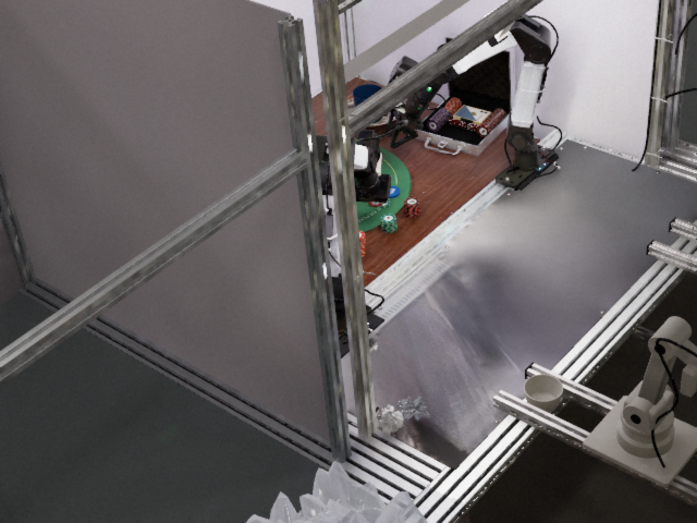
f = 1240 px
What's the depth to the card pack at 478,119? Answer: 3.51 m
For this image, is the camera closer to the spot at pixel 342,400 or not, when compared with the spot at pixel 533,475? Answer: yes
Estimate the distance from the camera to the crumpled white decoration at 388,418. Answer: 2.56 m
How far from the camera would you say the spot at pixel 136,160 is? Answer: 2.51 m
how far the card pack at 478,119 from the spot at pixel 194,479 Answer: 1.46 m
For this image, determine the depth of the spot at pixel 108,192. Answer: 2.66 m
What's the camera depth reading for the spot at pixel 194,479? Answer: 2.55 m
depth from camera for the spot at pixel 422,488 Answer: 2.49 m
